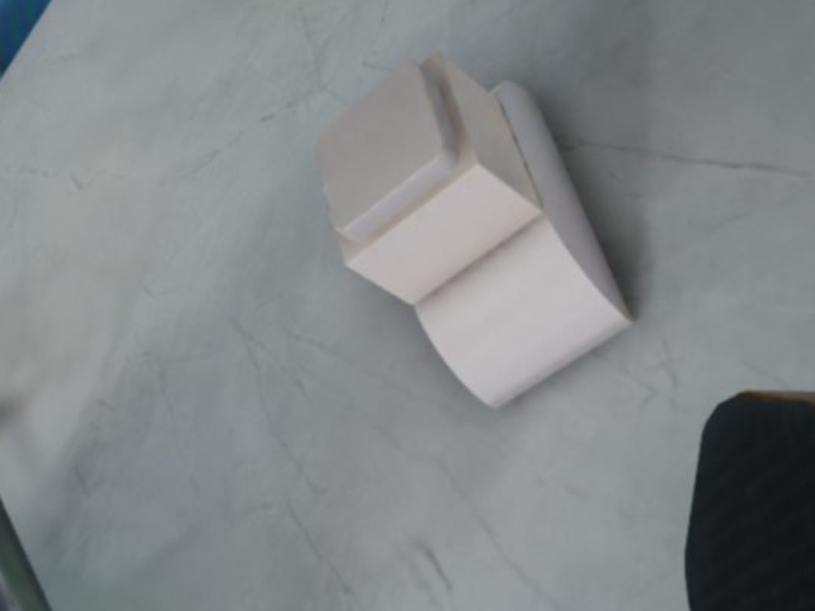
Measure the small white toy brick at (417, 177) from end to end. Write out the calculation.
True size ≈ 3.7 cm
Edges: (361, 98), (476, 259)
Size in pixels = √((476 - 361)² + (259 - 98)²) = 198 px
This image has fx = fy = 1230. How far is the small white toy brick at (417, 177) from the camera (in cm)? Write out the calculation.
Depth = focal length · true size / size in pixels = 1230 · 3.7 / 198 = 23.0 cm
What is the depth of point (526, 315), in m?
0.223
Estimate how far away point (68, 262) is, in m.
0.383
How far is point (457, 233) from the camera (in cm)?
22.1
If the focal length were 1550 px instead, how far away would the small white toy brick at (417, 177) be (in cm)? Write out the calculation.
Depth = focal length · true size / size in pixels = 1550 · 3.7 / 198 = 29.0 cm
